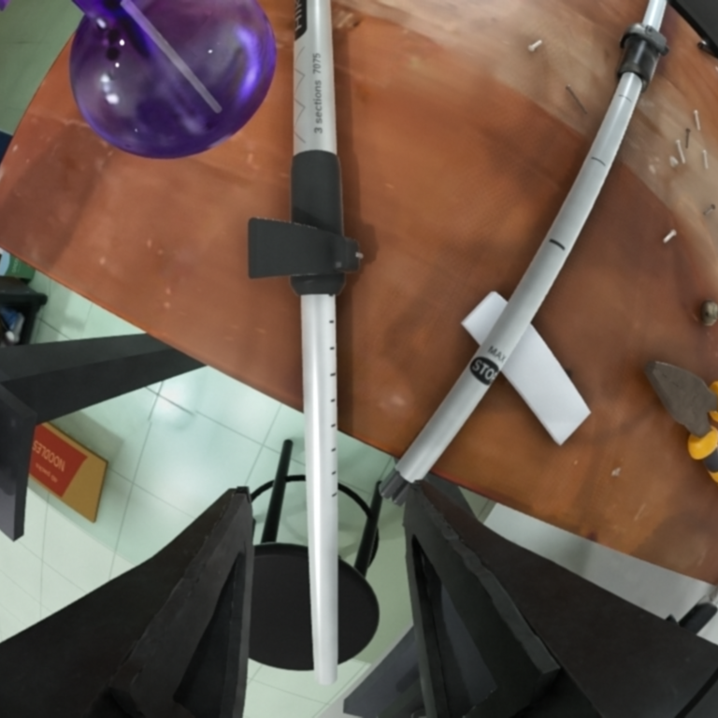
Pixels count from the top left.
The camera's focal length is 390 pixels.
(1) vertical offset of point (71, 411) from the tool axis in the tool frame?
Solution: The TCP, moving up or down in the end effector's frame to center on point (71, 411), needs to go 12.0 centimeters down.
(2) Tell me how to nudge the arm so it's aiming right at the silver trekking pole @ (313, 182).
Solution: The move is 0.3 centimeters left and 7.6 centimeters up.
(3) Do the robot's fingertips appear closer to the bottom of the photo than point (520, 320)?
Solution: Yes.
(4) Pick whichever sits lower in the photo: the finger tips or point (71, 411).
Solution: The finger tips are lower in the photo.
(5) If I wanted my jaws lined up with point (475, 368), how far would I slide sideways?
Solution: Should be 6.2 centimeters right.
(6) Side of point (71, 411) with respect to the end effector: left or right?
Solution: Left for point (71, 411).
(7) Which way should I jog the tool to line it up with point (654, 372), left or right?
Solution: Pretty sure it's right.
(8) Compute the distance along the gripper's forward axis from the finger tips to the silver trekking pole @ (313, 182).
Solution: About 9.1 centimeters.
